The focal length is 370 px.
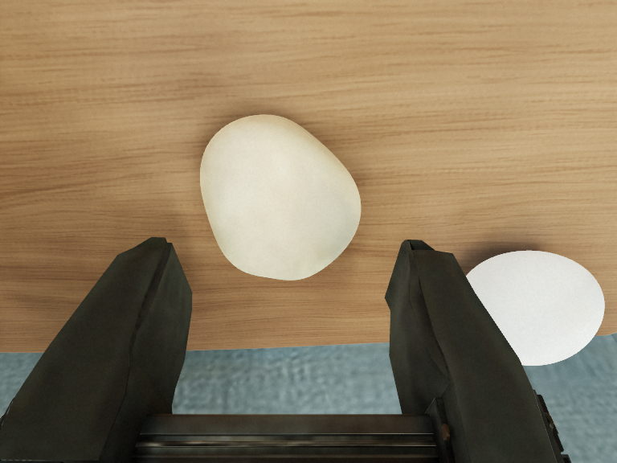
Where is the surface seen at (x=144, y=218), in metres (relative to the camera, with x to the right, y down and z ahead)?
(-0.058, -0.005, 0.133)

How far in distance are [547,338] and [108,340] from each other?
12.7 centimetres

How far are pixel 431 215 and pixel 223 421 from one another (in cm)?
9.9

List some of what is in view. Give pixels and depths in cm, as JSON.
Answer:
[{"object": "beige potato", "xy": [296, 211], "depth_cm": 8.8}]

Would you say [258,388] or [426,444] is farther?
[258,388]

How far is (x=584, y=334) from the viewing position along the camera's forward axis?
12.3cm

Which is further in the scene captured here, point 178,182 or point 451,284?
point 178,182

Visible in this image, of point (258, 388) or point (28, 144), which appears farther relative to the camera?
point (258, 388)

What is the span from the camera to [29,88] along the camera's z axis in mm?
98

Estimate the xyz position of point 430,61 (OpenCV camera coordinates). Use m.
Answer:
(0.031, -0.043, 0.095)

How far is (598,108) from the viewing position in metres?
0.105

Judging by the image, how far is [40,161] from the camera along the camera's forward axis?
0.115m

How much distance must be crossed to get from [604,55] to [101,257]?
0.174 metres

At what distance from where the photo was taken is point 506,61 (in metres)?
0.096

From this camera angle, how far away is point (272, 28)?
0.089 m

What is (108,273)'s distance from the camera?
0.256 feet

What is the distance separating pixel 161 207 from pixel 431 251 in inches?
3.62

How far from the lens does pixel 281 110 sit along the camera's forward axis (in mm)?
104
